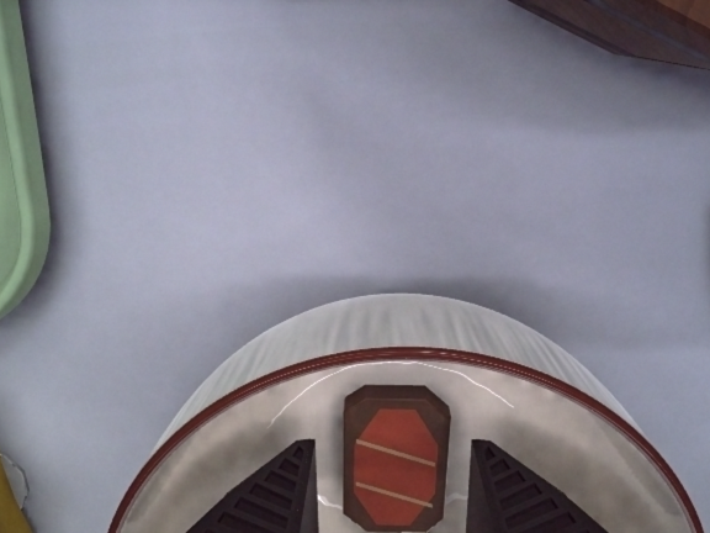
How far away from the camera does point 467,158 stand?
0.153 metres

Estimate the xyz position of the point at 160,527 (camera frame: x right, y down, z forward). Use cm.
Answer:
(-4.3, 5.8, 14.2)

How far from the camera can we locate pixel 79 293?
6.63 inches

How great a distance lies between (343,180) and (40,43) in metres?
0.076

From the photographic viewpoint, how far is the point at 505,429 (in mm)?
163

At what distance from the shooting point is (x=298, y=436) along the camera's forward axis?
0.166 meters

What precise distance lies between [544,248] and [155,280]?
3.96 inches

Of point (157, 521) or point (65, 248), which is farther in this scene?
point (65, 248)

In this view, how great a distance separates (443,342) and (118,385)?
112mm

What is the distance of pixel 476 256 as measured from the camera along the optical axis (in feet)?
0.529

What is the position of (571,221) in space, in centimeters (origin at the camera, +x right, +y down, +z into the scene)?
(5.4, -1.1, 15.7)

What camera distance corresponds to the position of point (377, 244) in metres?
0.161

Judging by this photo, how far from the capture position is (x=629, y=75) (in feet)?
0.476

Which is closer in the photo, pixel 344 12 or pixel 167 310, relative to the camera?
pixel 344 12

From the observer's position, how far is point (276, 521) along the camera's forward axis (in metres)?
0.124

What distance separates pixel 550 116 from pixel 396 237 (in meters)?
0.047
